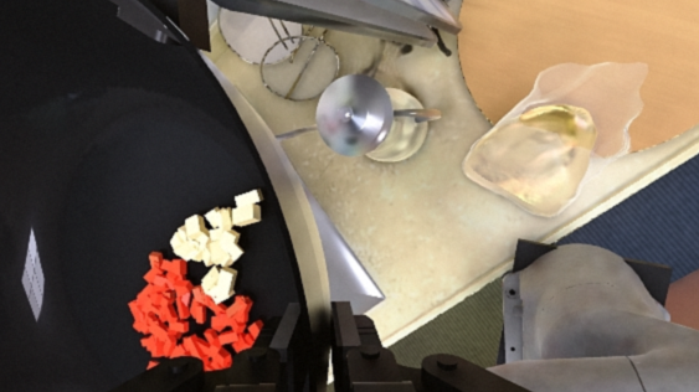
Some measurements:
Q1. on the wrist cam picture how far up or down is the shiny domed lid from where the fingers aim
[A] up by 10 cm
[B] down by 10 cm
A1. [A] up by 10 cm

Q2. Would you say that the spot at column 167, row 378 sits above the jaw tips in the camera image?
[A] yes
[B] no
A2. [B] no

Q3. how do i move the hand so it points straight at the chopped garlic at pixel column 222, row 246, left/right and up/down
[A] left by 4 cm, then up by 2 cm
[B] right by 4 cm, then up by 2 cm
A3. [A] left by 4 cm, then up by 2 cm

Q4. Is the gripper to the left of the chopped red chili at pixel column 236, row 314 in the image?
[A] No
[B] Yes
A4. [A] No

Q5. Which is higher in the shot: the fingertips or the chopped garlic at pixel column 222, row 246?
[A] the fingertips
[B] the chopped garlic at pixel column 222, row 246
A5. [B] the chopped garlic at pixel column 222, row 246

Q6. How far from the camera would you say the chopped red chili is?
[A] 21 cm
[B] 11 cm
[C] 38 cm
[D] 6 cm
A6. [A] 21 cm

